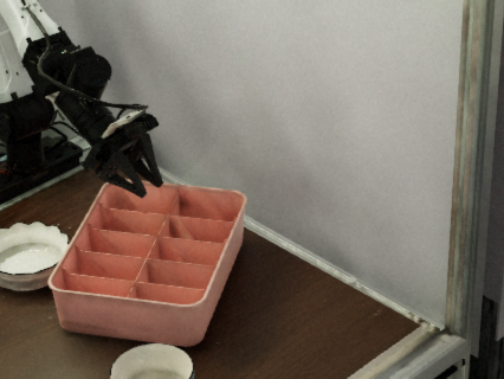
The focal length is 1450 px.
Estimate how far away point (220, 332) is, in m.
2.128
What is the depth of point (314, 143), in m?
2.258
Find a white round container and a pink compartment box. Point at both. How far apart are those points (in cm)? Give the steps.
White round container: at (34, 244), depth ≈ 231.2 cm
Pink compartment box: at (173, 280), depth ≈ 218.1 cm
Gap across the image ≈ 23.1 cm
Depth gap = 231.2 - 218.1 = 13.1 cm
Distance = √(gap across the image² + depth gap²) = √(23.1² + 13.1²) = 26.6 cm
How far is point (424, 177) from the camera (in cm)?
210.7
